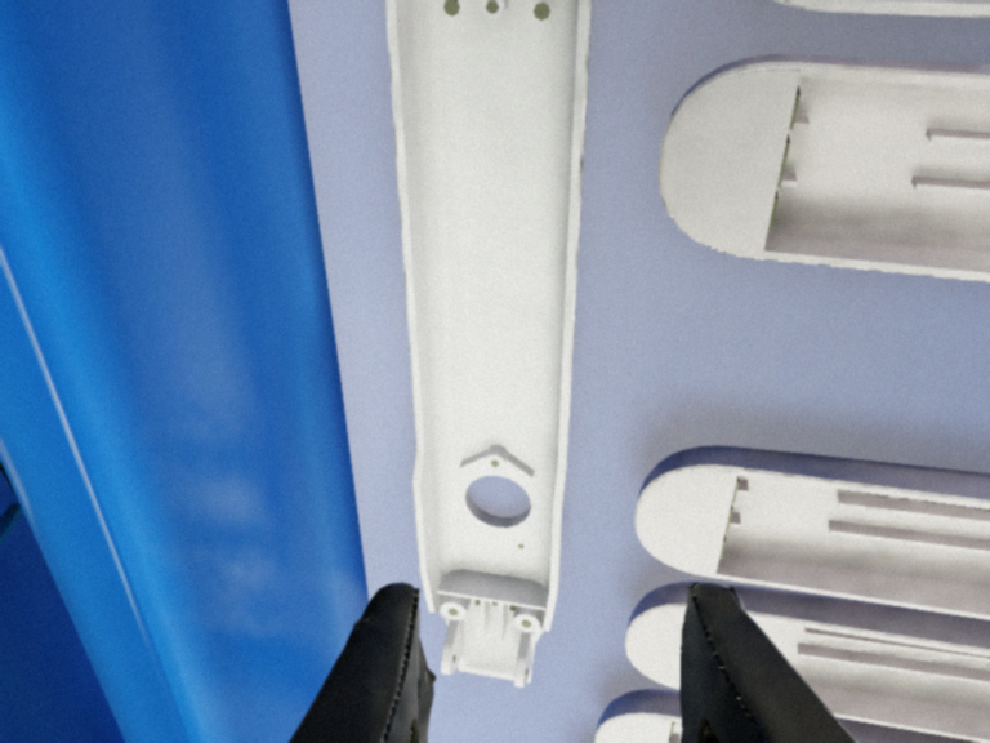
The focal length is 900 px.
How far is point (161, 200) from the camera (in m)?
0.108
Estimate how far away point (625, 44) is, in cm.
12.8
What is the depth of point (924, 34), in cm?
11.9
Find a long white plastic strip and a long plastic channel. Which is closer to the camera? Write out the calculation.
Long white plastic strip: pixel (757, 148), depth ≈ 12.0 cm
Long plastic channel: pixel (496, 599), depth ≈ 18.6 cm
Compare the depths: 12.0 < 18.6
Answer: long white plastic strip
